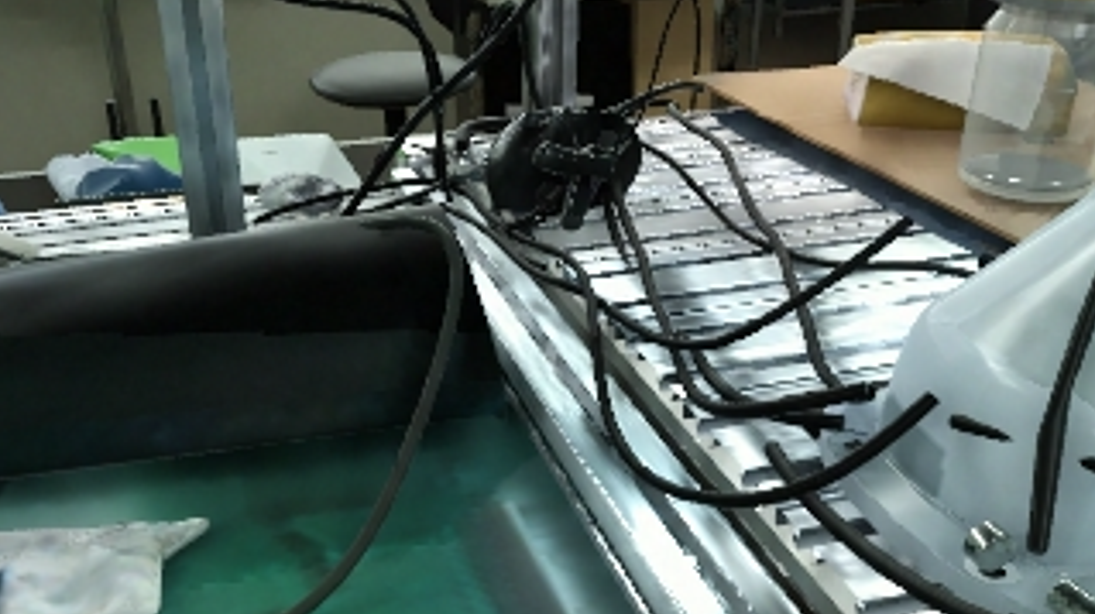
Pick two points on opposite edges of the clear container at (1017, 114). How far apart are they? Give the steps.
Actual size ≈ 10.6 cm
Edge pixels: (1026, 201), (1064, 14)
Apparent size = √((1064 - 1026)² + (201 - 14)²) = 191 px
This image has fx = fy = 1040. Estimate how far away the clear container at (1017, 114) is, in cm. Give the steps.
Distance from the camera = focal length · actual size / apparent size = 1040 · 10.6 / 191 = 57.7 cm
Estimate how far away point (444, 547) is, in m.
0.438
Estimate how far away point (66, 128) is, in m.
2.130
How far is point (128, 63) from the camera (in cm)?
210.8
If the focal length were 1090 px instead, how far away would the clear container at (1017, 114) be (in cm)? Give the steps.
Distance from the camera = focal length · actual size / apparent size = 1090 · 10.6 / 191 = 60.5 cm
